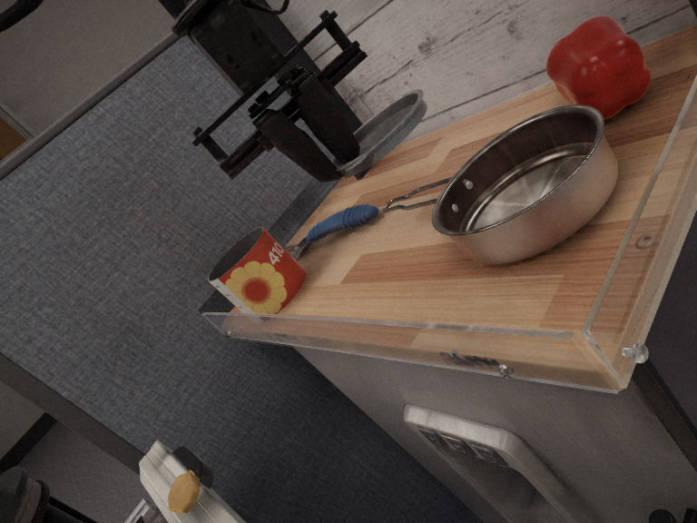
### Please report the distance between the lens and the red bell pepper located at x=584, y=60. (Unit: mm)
Approximately 276 mm.

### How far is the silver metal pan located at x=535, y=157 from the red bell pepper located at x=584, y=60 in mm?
Approximately 57 mm.

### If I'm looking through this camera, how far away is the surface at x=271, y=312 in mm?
Approximately 421 mm.

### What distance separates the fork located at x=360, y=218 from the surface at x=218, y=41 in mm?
Approximately 205 mm.

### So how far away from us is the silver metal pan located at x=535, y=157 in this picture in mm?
Approximately 304 mm.

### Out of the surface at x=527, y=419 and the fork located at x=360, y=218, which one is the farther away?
The fork located at x=360, y=218.

